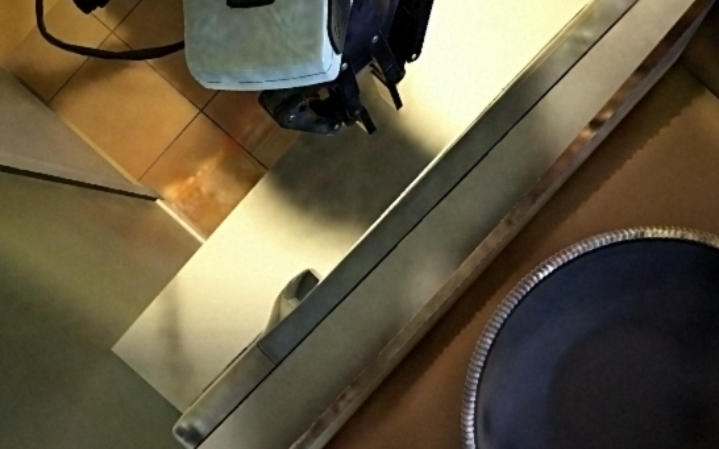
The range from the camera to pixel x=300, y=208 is 72.2 cm.
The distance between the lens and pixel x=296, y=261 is 72.0 cm.
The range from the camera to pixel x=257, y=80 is 23.4 cm.
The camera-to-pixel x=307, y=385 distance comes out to 41.3 cm.
